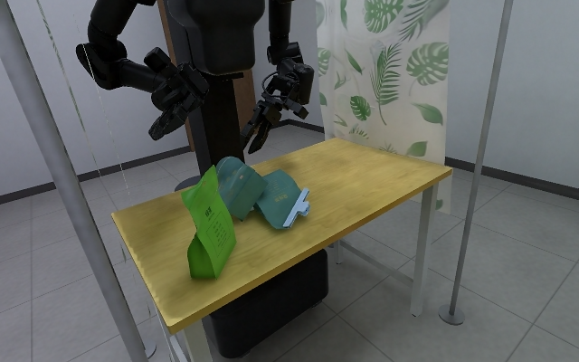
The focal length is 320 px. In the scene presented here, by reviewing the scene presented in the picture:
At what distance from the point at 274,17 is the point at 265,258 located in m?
0.865

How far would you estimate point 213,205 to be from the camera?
0.758m

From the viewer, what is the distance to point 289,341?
1.407 meters

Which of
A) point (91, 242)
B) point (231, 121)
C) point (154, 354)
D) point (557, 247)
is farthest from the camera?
point (557, 247)

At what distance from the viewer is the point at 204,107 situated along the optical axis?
1173 mm

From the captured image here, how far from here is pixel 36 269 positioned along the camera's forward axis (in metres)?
2.033

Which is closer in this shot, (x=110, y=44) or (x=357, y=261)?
(x=110, y=44)

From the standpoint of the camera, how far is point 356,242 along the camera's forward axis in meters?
2.012

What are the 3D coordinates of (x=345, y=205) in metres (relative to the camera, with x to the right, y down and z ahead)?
(0.172, 0.077, 0.979)

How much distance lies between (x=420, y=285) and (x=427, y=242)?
22.3 cm

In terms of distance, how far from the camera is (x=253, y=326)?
1239mm

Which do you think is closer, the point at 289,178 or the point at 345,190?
the point at 289,178

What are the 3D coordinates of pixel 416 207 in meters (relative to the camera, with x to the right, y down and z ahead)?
(0.936, 0.197, 2.337)

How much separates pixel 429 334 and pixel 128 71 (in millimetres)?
1539

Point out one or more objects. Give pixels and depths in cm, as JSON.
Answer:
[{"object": "light blue bag clip", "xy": [298, 205], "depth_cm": 91.9}, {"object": "green tea bag pouch", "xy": [210, 204], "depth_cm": 74.2}, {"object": "teal tea bag pouch", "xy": [280, 188], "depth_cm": 96.8}]

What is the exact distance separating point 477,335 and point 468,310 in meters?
0.133

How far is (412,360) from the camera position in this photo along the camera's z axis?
1.282m

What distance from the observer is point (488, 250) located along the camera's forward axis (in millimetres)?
1849
